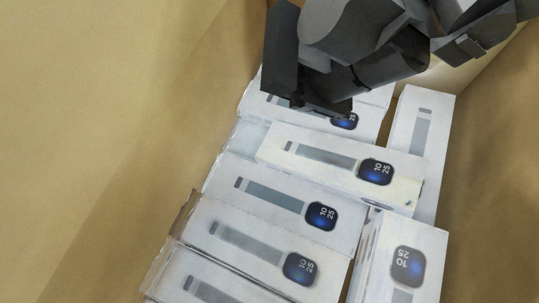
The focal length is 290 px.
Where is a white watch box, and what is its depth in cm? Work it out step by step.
Position in the image: (237, 231)
Opposite edges: (180, 208), (341, 288)
Apparent size = sqrt((341 - 180)^2 + (288 - 208)^2) = 180 px
Real size ≈ 24.6 cm
Distance from the camera = focal length * real size / apparent size = 290 * 24.6 / 180 = 39.6 cm
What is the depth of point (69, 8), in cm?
21.9
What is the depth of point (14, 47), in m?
0.193
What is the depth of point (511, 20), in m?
0.204
